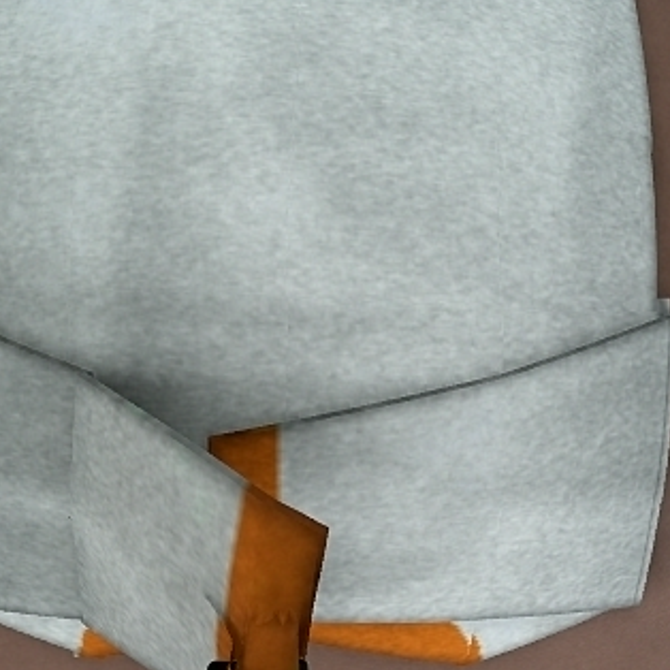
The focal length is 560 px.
What is the direct line distance between the surface at <489, 425> and the surface at <246, 370>?
=> Somewhere around 84 mm.
Determine whether the surface at <508, 112> is located at a distance greater than 390 mm from the camera. Reply YES or NO.
=> NO
Distance from camera to the surface at <231, 333>: does it exceed 90 mm? Reply YES or NO.
=> YES
